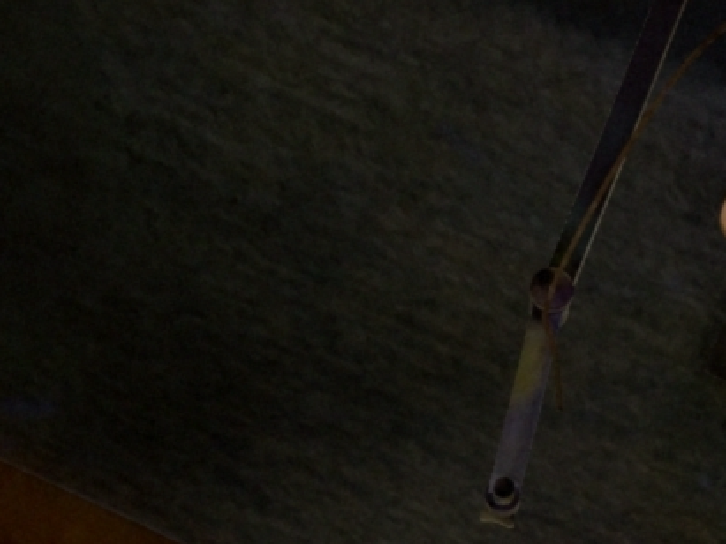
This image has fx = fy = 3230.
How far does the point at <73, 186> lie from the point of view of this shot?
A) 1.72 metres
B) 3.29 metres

B

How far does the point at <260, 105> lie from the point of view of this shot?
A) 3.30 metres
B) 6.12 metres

A

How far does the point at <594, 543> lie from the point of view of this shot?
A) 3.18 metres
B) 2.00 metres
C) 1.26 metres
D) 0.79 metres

A

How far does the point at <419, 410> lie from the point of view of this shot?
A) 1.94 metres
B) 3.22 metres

B

